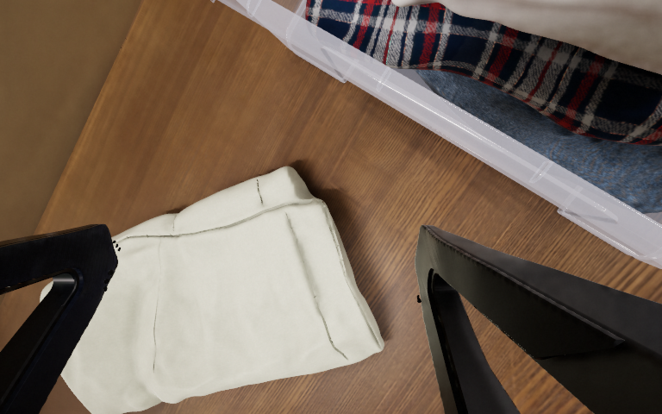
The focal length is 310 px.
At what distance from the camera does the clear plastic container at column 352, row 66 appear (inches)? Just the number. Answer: 5.6
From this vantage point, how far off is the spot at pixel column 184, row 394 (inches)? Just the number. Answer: 11.0
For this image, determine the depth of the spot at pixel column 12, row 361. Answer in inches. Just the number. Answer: 2.6
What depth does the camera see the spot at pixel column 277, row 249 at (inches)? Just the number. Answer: 10.1
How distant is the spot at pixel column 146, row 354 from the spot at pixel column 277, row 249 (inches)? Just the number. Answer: 7.1
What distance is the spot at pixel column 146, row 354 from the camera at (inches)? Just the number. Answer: 11.8
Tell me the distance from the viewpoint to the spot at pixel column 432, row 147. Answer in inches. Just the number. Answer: 10.4
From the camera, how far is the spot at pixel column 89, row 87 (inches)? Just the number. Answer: 13.2
